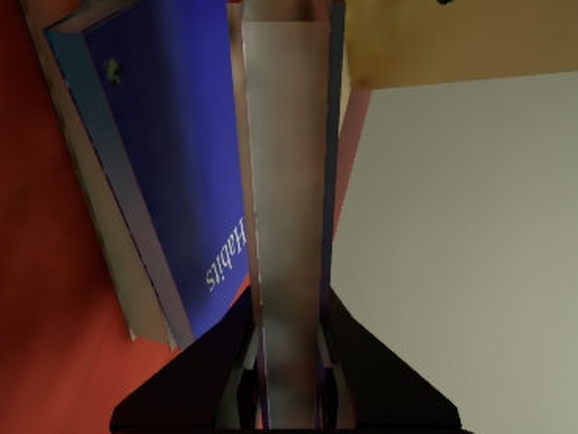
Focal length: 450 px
Which is more close to camera, the point at 401,234 or the book @ 289,285?
=> The book @ 289,285.
Distance of the point at 304,126 from camera < 56 millimeters?
=> nope
From where this photo was taken, how far away is the point at 406,209?
=> The camera is 1601 millimeters from the point at 406,209.
what is distance between the point at 401,234 and the point at 500,412
=> Just about 636 millimeters.
